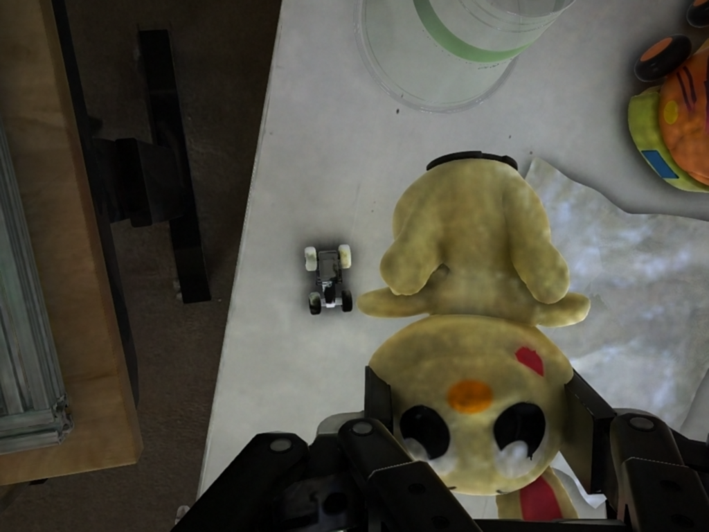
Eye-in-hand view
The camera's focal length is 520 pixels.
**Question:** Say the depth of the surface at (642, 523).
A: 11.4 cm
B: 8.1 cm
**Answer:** B

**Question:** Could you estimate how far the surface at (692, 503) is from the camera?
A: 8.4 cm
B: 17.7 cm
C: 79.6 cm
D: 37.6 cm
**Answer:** A

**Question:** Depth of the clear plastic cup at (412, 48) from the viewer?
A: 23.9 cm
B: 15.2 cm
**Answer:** A

